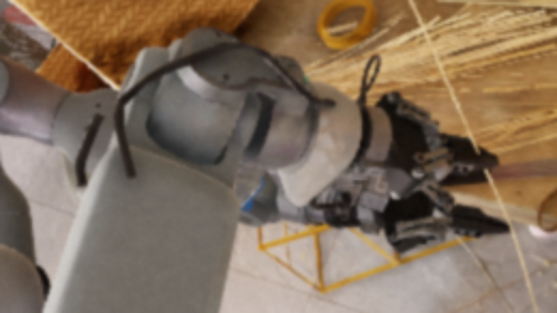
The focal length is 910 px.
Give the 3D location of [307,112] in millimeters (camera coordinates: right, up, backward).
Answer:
(22, 33, -675)

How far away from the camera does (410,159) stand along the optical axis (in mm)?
735

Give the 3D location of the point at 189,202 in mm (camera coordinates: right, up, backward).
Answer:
(-57, -29, -581)

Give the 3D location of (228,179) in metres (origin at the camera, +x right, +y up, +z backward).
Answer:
(-0.035, -0.015, -0.627)

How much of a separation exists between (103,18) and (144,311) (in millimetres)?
931

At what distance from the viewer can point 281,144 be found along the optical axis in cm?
66.8

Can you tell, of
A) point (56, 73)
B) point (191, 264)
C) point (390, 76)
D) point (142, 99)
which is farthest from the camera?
point (56, 73)

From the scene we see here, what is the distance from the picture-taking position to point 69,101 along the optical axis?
1.08 metres

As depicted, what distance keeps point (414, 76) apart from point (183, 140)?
80.0 centimetres

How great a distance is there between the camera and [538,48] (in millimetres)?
1271

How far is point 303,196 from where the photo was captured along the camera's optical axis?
2.398 ft

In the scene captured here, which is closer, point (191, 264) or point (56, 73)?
point (191, 264)

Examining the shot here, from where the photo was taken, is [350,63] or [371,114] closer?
[371,114]

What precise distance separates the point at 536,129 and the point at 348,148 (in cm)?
59.5

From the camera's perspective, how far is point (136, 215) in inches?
22.01

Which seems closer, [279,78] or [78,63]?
[279,78]

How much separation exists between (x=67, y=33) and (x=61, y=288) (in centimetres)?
89.2

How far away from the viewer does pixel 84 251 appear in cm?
53.7

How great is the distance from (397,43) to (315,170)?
29.32 inches

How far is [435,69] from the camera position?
53.03 inches

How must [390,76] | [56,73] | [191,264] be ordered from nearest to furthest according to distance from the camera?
[191,264] → [390,76] → [56,73]

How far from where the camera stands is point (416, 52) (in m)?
1.39

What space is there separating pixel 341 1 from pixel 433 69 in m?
0.25
